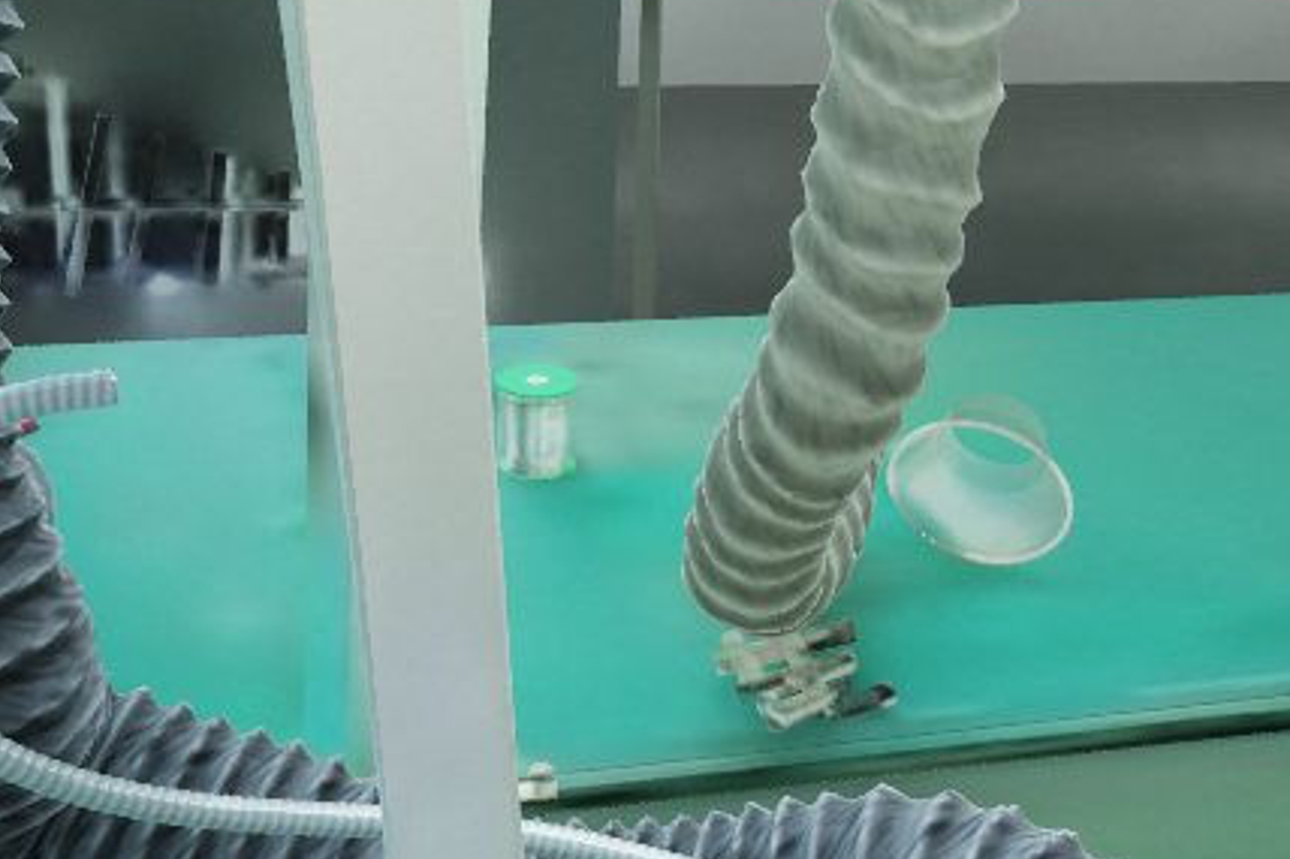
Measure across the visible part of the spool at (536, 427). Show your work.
True size ≈ 8.2 cm
Opposite edges: (536, 365), (536, 481)
Size in the image = 481 − 365 = 116 px
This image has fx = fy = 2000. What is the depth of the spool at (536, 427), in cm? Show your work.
Depth = focal length × true size / size in the image = 2000 × 8.2 / 116 = 141.4 cm
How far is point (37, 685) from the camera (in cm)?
58.0
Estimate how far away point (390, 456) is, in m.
0.486
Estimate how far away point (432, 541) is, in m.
0.498
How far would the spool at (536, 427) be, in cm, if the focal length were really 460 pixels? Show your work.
Depth = focal length × true size / size in the image = 460 × 8.2 / 116 = 32.5 cm
